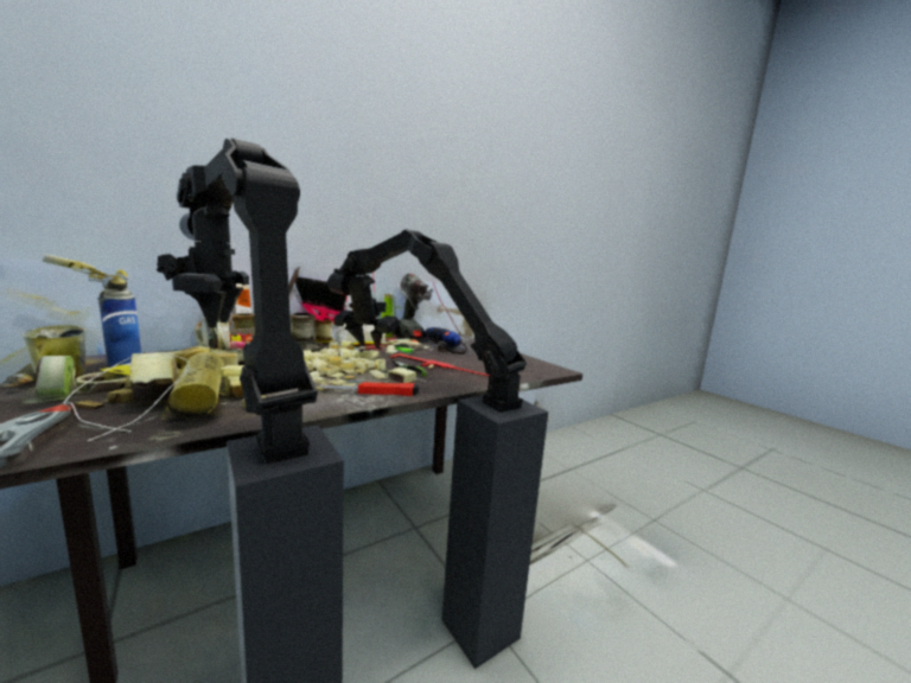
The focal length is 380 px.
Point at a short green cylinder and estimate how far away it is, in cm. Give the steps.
Position in the image: (58, 381)
Edge pixels: (54, 355), (54, 397)
Size in pixels = 397 − 355 = 42 px
True size ≈ 7.6 cm
Distance = focal length × true size ÷ size in pixels = 380 × 7.6 ÷ 42 = 68.8 cm
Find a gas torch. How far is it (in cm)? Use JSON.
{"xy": [126, 314], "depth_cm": 86.3}
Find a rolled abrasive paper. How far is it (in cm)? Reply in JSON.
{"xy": [189, 395], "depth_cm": 74.7}
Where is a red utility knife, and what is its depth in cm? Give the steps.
Position in the image: (392, 389)
Edge pixels: (321, 387), (418, 389)
Size in pixels = √((418 − 321)² + (389 − 387)²) = 97 px
True size ≈ 20.9 cm
Distance = focal length × true size ÷ size in pixels = 380 × 20.9 ÷ 97 = 81.9 cm
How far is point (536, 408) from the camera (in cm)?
82.7
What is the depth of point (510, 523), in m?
0.819
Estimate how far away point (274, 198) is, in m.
0.514
